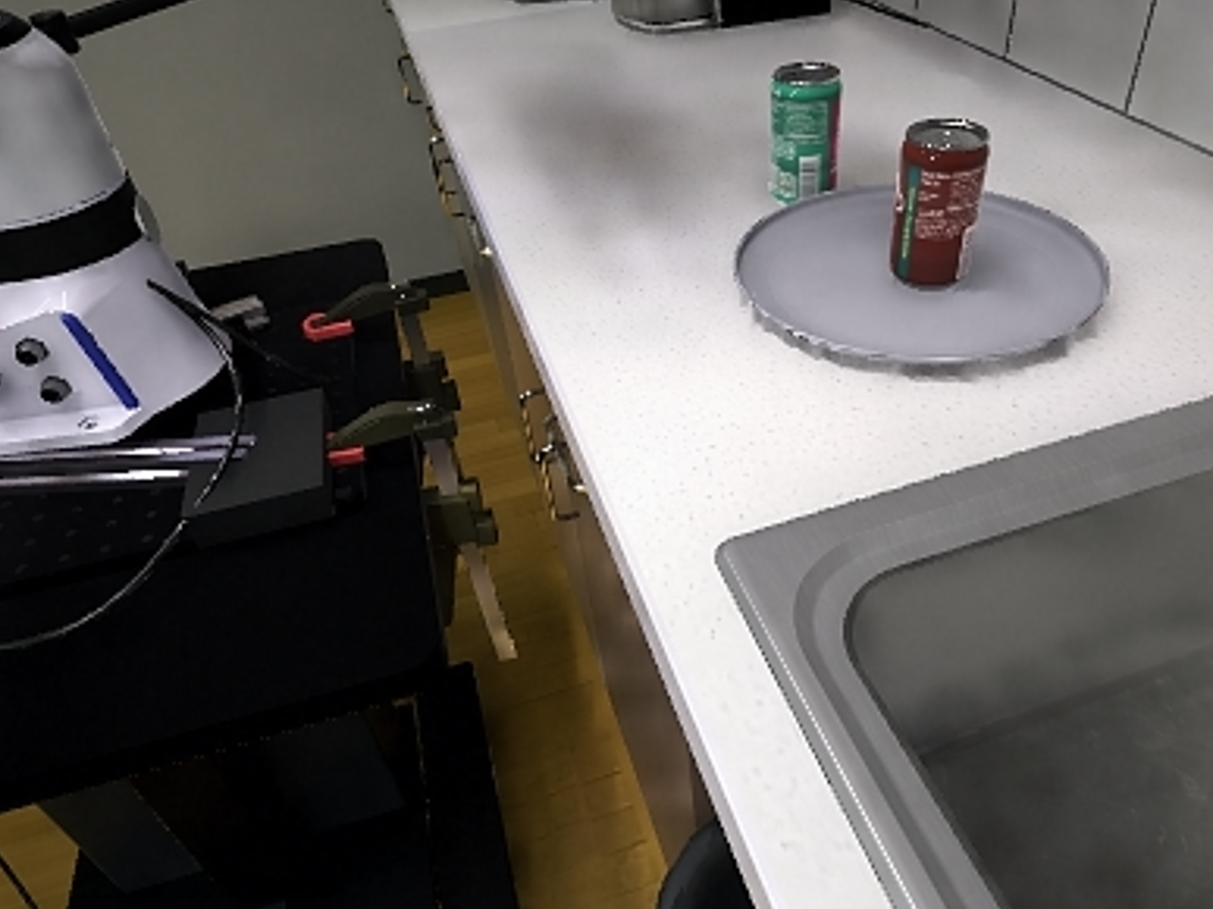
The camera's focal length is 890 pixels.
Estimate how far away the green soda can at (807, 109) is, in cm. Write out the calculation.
Actual size ≈ 10.3 cm
Edge pixels: (807, 63), (807, 196)
Size in the image = 196 - 63 = 133 px
Distance = focal length · actual size / size in the image = 890 · 10.3 / 133 = 68.9 cm
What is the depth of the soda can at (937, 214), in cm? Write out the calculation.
Actual size ≈ 11.4 cm
Edge pixels: (929, 291), (948, 119)
Size in the image = √((948 - 929)² + (291 - 119)²) = 173 px
Distance = focal length · actual size / size in the image = 890 · 11.4 / 173 = 58.6 cm
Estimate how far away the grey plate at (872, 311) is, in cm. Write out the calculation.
Actual size ≈ 26.6 cm
Edge pixels: (733, 272), (1108, 272)
Size in the image = 1108 - 733 = 375 px
Distance = focal length · actual size / size in the image = 890 · 26.6 / 375 = 63.1 cm
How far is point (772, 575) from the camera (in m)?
0.441
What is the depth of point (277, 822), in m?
1.023
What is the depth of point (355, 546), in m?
0.596
